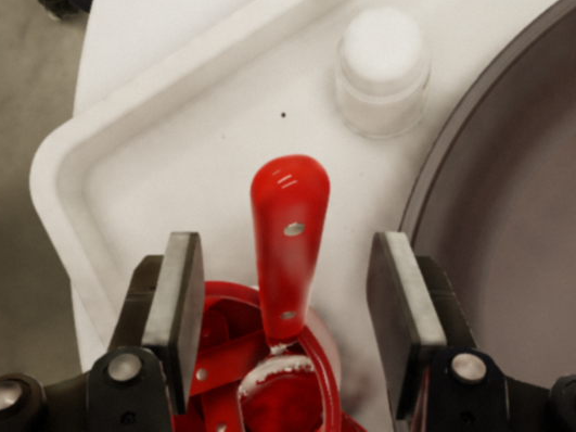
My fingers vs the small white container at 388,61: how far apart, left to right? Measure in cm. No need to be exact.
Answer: Estimate: 4 centimeters right.
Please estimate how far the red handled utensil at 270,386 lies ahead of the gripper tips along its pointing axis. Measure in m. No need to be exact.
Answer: 0.06 meters from the fingertips.
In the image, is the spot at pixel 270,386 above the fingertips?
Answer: No.
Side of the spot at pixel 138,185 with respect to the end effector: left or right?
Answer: left
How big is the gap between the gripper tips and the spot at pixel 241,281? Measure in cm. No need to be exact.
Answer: The fingertips are 14 centimeters from the spot at pixel 241,281.
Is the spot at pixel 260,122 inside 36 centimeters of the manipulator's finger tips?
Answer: yes
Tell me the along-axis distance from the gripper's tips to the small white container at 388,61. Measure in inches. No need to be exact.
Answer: Looks like 4 inches.
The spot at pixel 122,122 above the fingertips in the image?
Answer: Yes.
